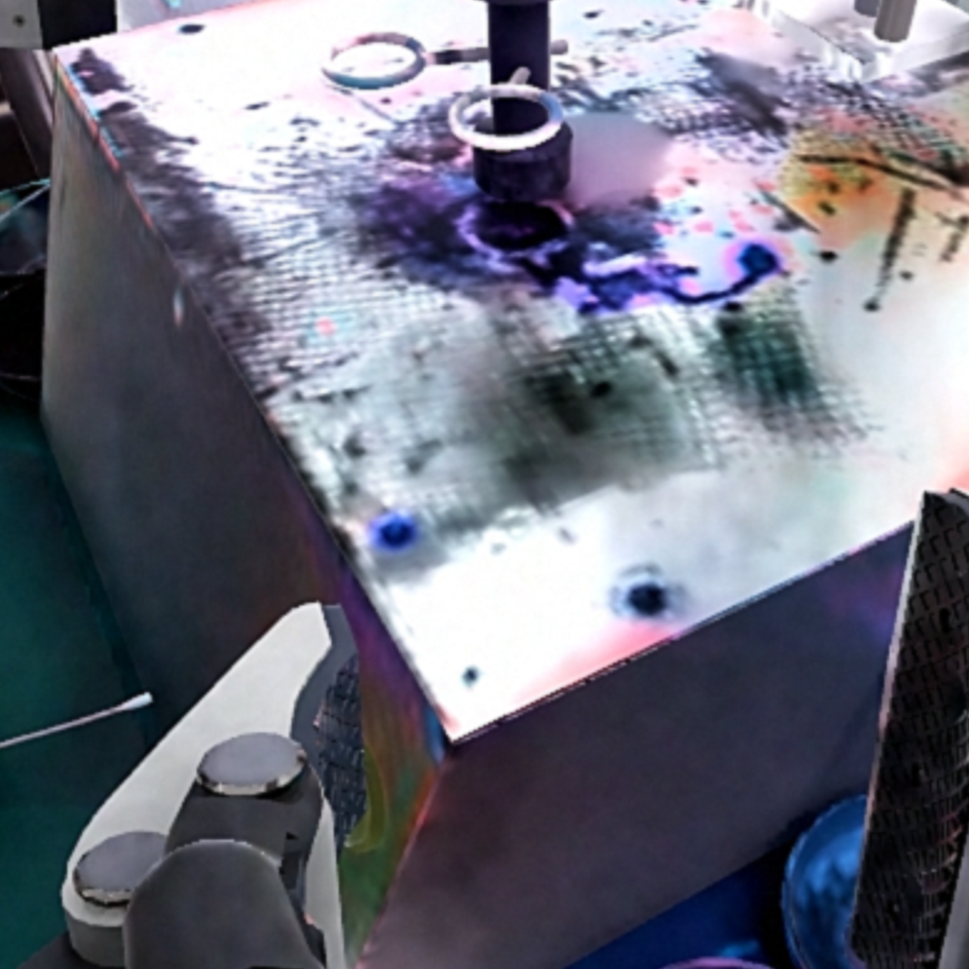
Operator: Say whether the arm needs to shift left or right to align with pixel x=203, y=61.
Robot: left
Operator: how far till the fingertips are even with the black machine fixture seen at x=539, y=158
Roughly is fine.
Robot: 19 cm
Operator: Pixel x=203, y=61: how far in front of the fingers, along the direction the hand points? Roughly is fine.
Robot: 27 cm
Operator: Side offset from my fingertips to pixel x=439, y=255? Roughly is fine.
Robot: left 3 cm
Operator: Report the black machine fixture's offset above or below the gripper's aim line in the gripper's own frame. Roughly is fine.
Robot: up 4 cm
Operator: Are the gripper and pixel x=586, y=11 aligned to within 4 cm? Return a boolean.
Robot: false
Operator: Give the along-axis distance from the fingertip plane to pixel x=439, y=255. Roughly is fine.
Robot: 17 cm
